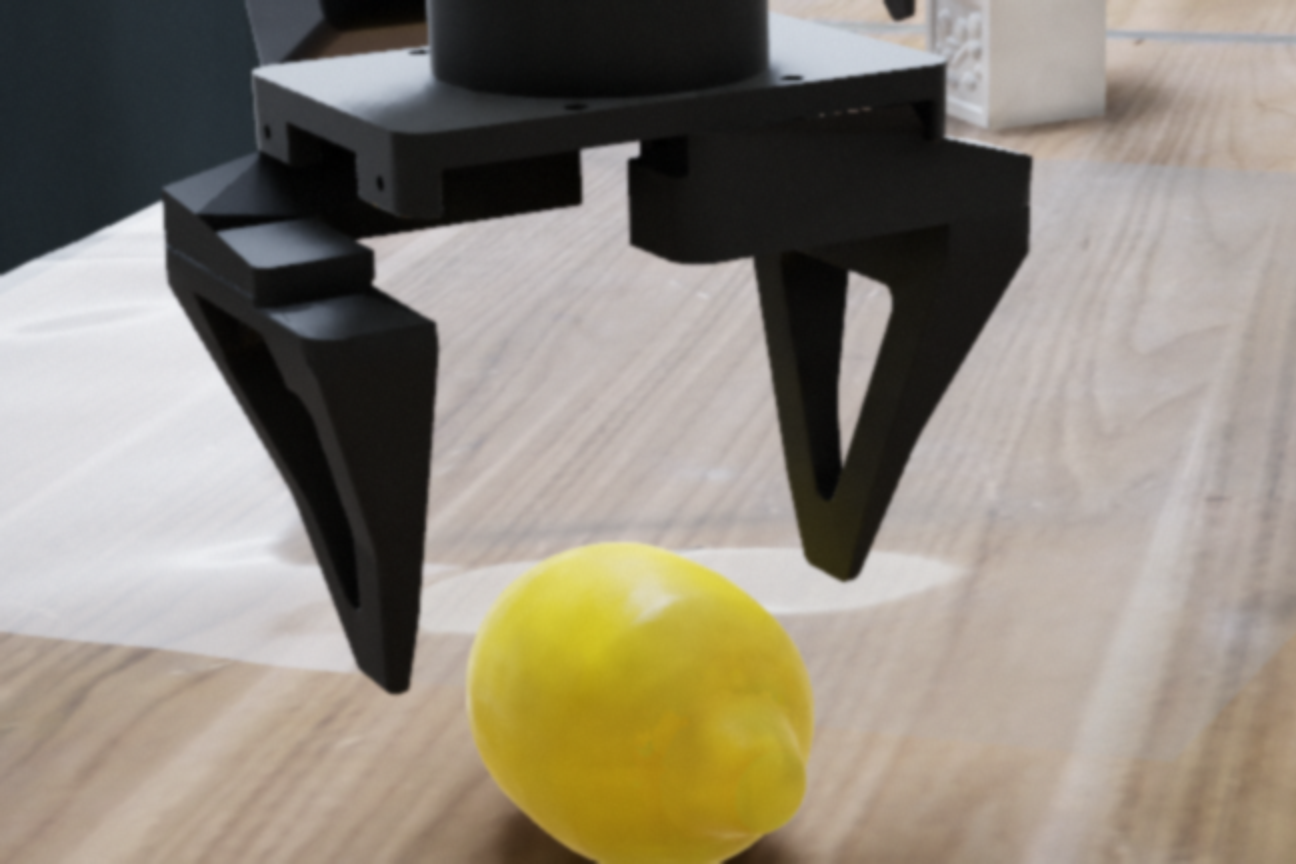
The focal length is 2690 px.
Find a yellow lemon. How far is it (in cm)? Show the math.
Pixel: (609, 691)
Edges: (466, 703), (814, 703)
Size in pixels = 814 - 466 = 348 px
True size ≈ 6.4 cm
Depth = focal length · true size / size in pixels = 2690 · 6.4 / 348 = 49.5 cm
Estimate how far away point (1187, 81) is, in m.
1.13
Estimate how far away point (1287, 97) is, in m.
1.10
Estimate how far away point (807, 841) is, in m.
0.50
